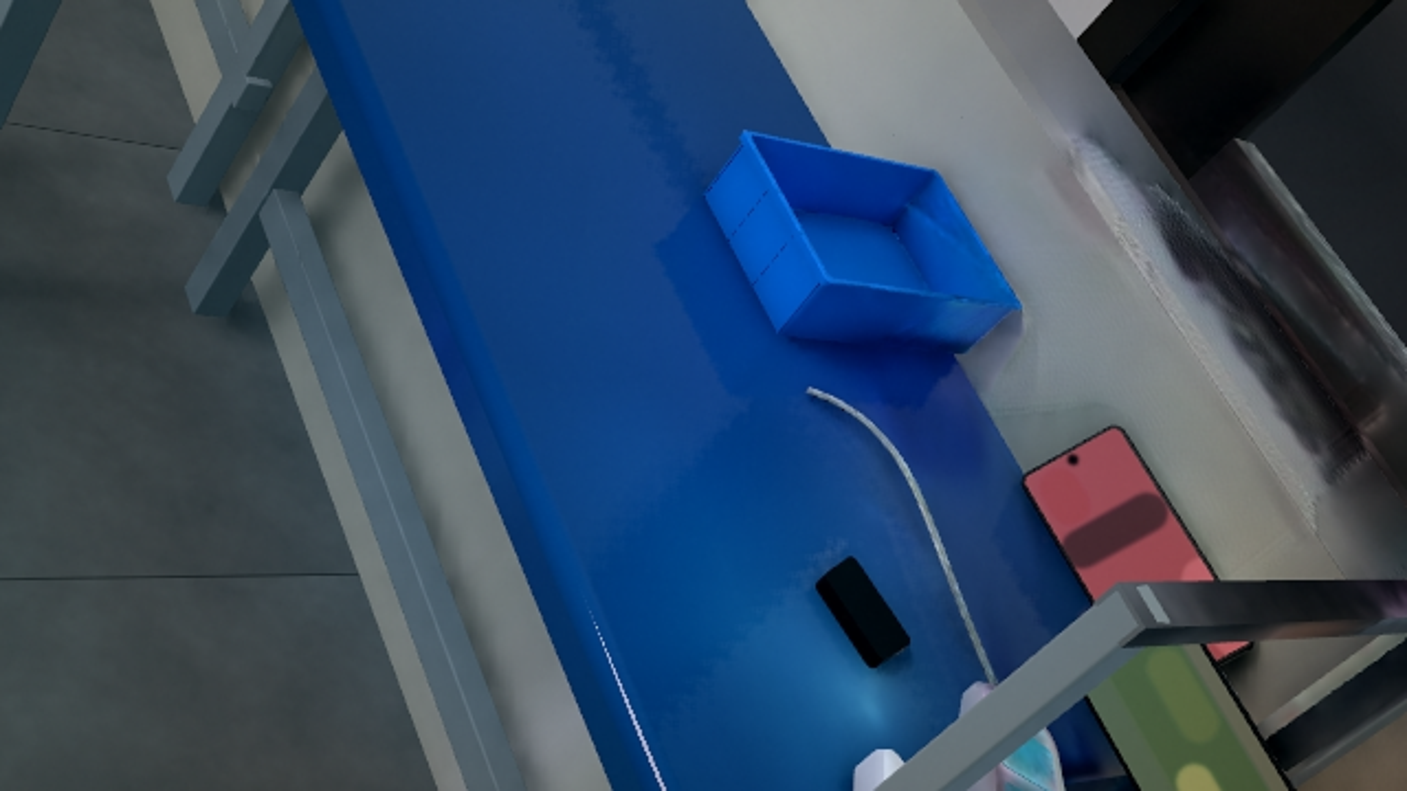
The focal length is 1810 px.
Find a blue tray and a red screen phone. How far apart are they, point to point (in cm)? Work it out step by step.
Blue tray: pixel (847, 271), depth ≈ 122.7 cm
Red screen phone: pixel (1111, 508), depth ≈ 115.0 cm
Offset across the image ≈ 22.4 cm
Depth offset = 122.7 - 115.0 = 7.7 cm
Distance = √(offset across the image² + depth offset²) = √(22.4² + 7.7²) = 23.7 cm
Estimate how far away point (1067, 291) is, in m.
1.211
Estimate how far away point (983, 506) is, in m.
1.137
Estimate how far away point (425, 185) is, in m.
1.020
